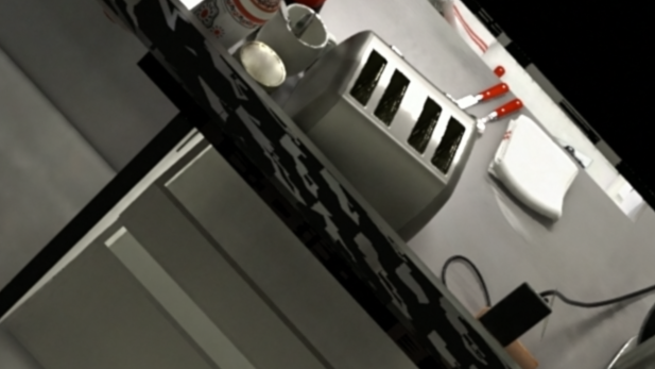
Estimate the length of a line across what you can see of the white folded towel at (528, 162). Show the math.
True span ≈ 14.5 cm
Edge pixels: (503, 139), (563, 195)
Apparent span = √((563 − 503)² + (195 − 139)²) = 82 px
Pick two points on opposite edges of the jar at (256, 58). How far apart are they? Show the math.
True span ≈ 8.7 cm
Edge pixels: (243, 43), (281, 84)
Apparent span = √((281 − 243)² + (84 − 43)²) = 56 px
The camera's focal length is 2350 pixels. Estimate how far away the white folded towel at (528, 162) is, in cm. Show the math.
Distance = focal length × true span / apparent span = 2350 × 14.5 / 82 = 415.5 cm
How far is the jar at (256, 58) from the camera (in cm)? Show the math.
Distance = focal length × true span / apparent span = 2350 × 8.7 / 56 = 365.1 cm
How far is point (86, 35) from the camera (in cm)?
458.7
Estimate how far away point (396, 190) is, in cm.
369.7
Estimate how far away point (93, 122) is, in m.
4.678
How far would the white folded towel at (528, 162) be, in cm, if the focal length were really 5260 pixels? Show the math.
Distance = focal length × true span / apparent span = 5260 × 14.5 / 82 = 930.1 cm
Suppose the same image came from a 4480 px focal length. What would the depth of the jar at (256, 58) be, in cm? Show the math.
Distance = focal length × true span / apparent span = 4480 × 8.7 / 56 = 696.0 cm
